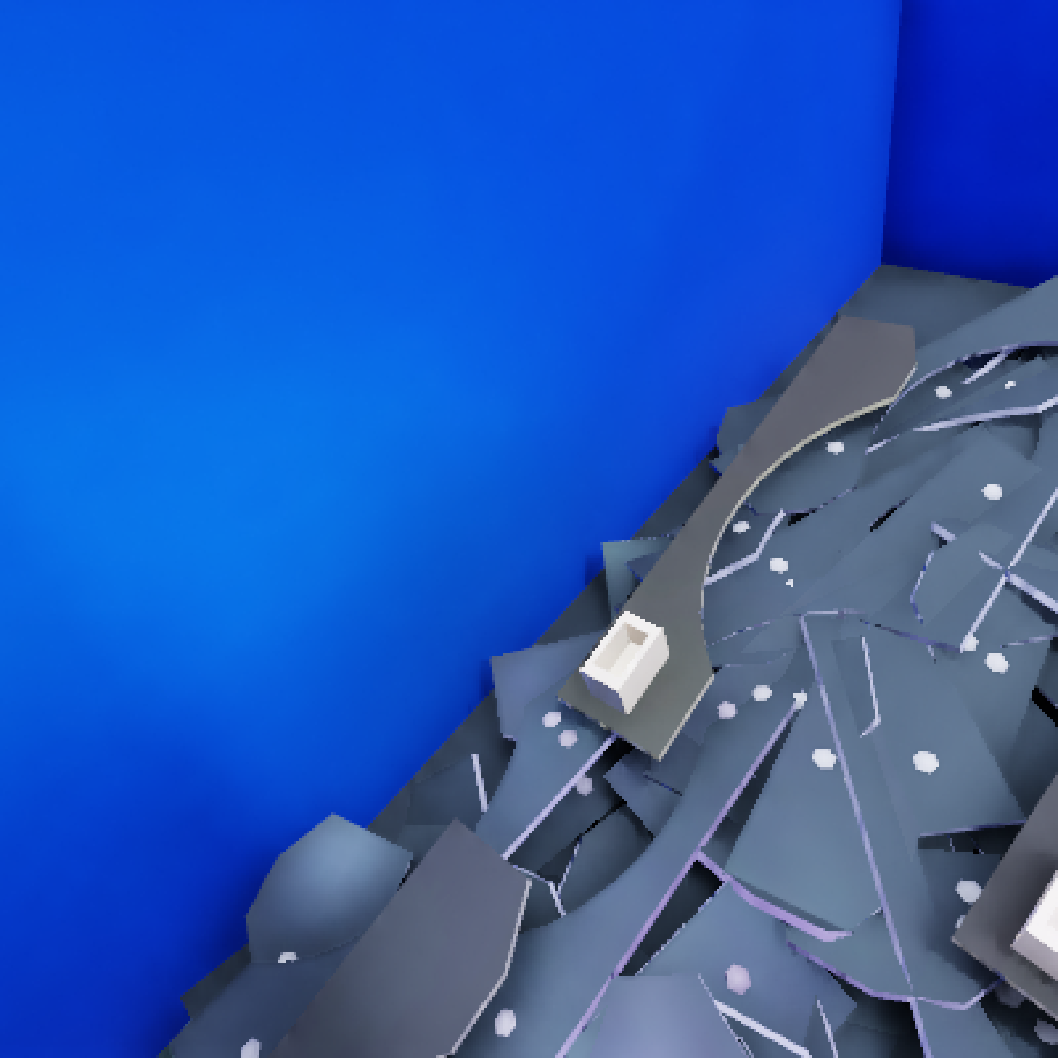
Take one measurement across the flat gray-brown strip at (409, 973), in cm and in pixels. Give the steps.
True span: about 1.1 cm
Edges: (362, 936), (473, 1023)
Span in the image = sqrt((473 - 362)^2 + (1023 - 936)^2) = 141 px
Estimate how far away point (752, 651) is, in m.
0.067
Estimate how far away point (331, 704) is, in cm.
6.3
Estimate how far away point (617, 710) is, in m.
0.061
